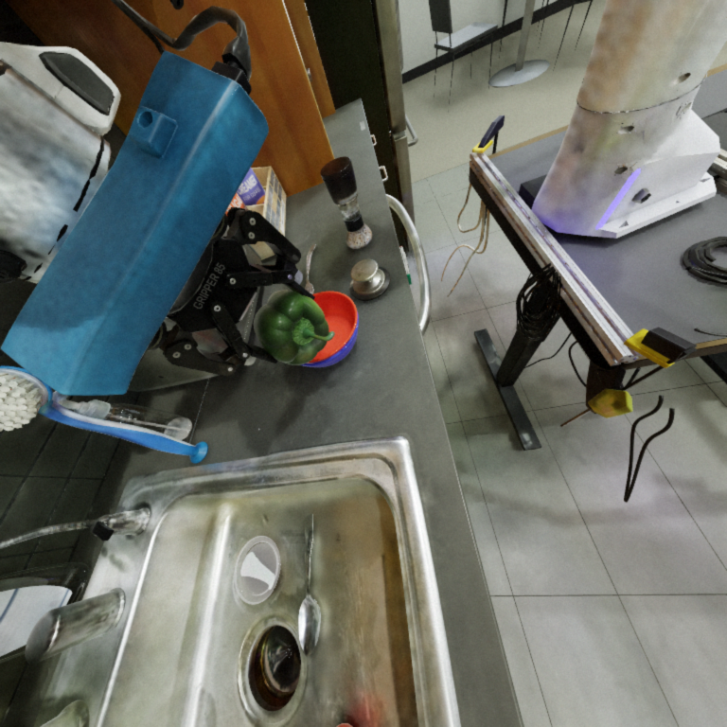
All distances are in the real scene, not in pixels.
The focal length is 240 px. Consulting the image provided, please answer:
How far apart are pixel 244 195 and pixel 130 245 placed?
64.3 centimetres

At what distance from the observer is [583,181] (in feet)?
1.087

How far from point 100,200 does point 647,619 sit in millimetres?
1398

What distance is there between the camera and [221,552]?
0.428 meters

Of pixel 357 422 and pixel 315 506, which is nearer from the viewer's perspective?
pixel 357 422

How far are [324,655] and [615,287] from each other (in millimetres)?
667

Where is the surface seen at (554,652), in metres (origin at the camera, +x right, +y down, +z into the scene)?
(0.585, 0.887, 0.722)

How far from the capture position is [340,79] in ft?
3.137

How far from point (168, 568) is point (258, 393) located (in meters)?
0.287

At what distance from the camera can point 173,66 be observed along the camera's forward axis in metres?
0.088

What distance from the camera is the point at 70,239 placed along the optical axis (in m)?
0.091

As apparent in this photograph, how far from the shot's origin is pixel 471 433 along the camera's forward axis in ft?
3.489

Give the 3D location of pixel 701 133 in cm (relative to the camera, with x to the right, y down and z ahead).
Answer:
(42.3, -28.7, 29.4)

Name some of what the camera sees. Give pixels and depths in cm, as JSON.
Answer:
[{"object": "spoon", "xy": [310, 611], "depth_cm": 35.8}, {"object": "small water tap", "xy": [126, 520], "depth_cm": 34.0}, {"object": "round lid", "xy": [246, 588], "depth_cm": 39.5}, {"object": "pepper grinder", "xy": [352, 222], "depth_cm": 48.2}, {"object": "green bell pepper", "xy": [282, 337], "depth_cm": 23.9}]

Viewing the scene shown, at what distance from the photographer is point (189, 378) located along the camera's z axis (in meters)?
0.429

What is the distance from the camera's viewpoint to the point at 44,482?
1.196 ft

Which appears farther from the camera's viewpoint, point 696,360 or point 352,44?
point 696,360

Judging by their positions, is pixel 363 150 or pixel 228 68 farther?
pixel 363 150
